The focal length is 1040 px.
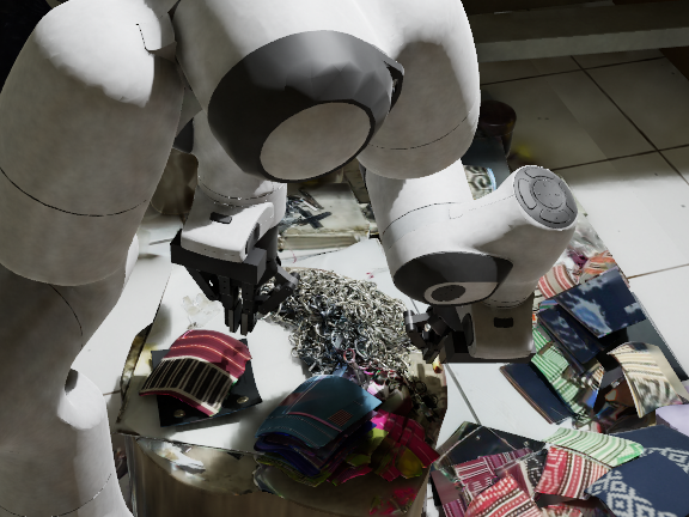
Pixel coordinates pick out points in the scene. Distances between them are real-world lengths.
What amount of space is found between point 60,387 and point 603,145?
1.430 meters

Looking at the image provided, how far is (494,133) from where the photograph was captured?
1.876 m

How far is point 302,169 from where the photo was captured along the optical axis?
1.962 ft

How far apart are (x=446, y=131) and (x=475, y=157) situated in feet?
3.545

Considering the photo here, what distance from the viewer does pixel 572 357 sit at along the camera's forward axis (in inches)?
59.76

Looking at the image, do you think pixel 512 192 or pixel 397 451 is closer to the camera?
pixel 512 192

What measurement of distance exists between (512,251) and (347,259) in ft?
2.478

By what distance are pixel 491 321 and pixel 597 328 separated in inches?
19.60

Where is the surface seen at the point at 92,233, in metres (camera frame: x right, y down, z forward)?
(-0.160, -0.016, 0.669)

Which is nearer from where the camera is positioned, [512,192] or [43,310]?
[43,310]

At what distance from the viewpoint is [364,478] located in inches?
45.17

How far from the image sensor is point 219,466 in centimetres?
114.9

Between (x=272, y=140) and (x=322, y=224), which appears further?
(x=322, y=224)

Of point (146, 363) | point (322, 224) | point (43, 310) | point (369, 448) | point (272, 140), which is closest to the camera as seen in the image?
point (272, 140)

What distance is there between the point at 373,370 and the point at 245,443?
17.7 cm

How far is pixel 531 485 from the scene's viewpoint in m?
1.288

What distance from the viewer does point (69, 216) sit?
65.0 cm

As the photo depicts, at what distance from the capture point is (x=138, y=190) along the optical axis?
0.657 m

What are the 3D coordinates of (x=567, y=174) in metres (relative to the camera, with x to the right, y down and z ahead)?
(0.415, -0.157, 1.922)

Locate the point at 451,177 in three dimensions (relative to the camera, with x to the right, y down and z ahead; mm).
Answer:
(100, -76, 972)

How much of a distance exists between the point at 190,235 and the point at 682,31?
4.198 feet

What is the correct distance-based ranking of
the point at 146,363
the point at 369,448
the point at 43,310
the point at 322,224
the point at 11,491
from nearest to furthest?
the point at 43,310, the point at 11,491, the point at 369,448, the point at 146,363, the point at 322,224

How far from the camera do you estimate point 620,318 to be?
148.8cm
